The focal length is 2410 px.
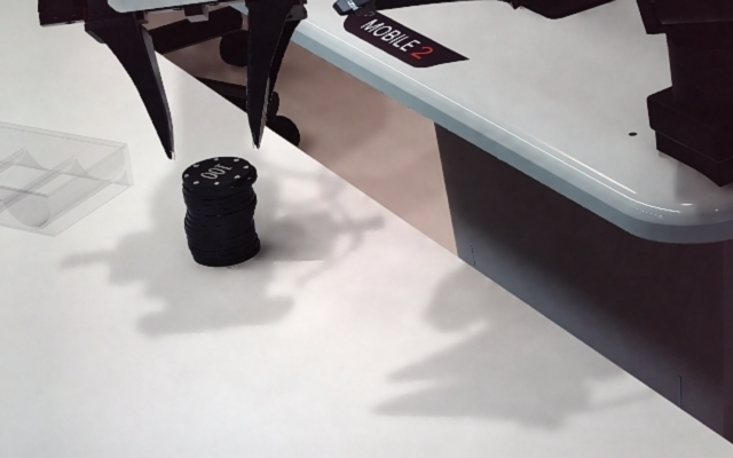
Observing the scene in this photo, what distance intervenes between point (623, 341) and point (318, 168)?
357 mm

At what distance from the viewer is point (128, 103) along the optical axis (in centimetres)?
157.0

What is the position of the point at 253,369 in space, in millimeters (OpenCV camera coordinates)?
(-57, 71, 1227)

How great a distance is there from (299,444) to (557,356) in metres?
0.140

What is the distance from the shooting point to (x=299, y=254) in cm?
133.9

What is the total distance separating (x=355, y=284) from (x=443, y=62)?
30.9 centimetres

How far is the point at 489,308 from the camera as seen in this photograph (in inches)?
49.35

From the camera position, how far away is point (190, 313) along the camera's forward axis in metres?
1.292

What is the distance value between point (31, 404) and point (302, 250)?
0.196m

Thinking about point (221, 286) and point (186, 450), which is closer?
point (186, 450)

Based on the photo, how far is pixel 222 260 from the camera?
1334mm

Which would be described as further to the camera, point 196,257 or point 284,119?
point 284,119

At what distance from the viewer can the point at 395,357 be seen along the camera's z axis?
1.219 metres

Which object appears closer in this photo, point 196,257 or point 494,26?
point 196,257

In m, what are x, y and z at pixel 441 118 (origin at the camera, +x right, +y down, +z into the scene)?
(0.048, -0.070, 1.538)

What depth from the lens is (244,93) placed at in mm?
3285

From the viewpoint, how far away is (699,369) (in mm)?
1629

